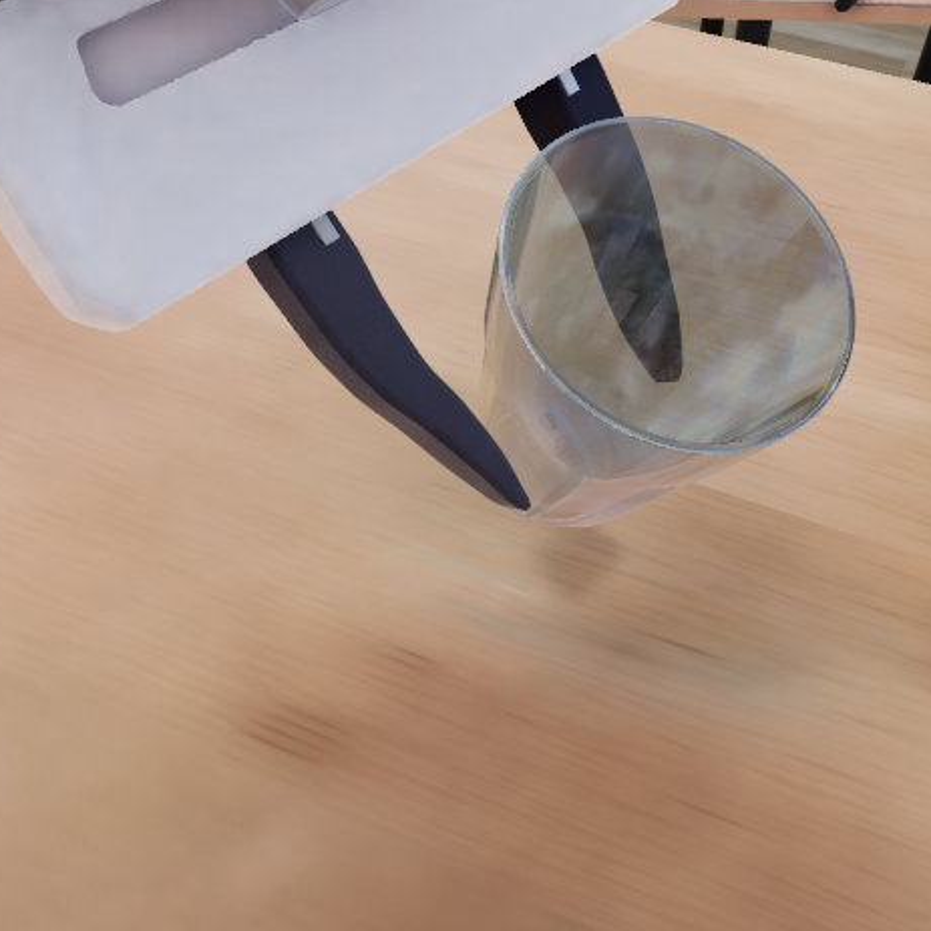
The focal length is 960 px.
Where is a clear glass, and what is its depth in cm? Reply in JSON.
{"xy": [652, 373], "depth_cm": 30.1}
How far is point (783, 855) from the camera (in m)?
0.278
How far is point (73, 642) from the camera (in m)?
0.315
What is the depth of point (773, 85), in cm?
46.1
